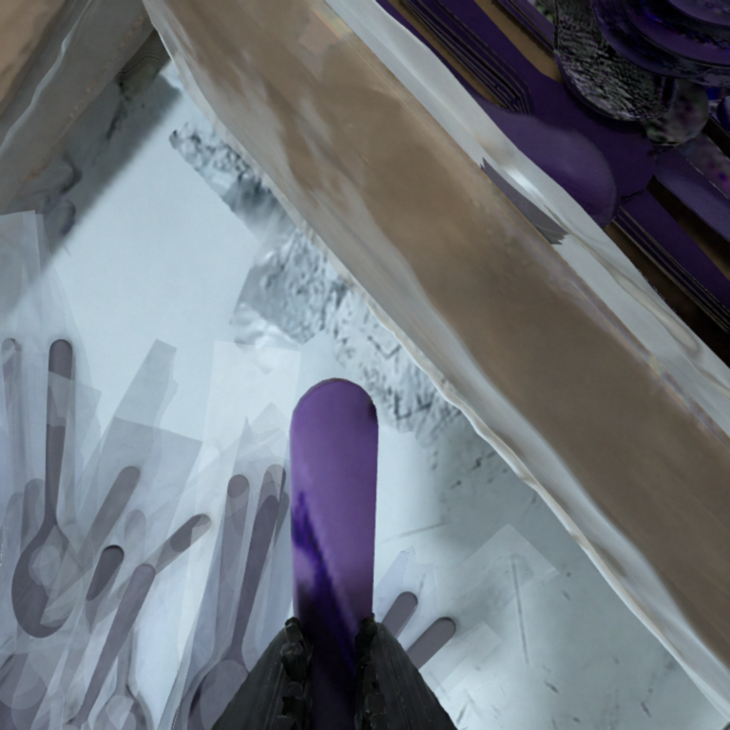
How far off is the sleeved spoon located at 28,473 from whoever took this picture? 321 mm.
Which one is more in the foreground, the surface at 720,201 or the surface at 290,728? I'd say the surface at 290,728.
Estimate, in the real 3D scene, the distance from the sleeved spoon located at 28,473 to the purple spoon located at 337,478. Around 298 mm.
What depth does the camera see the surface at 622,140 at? Depth: 234 mm.
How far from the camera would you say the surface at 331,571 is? Looks like 81 mm.
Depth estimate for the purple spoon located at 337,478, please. Its depth is about 79 mm.
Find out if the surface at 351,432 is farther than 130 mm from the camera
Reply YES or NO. NO
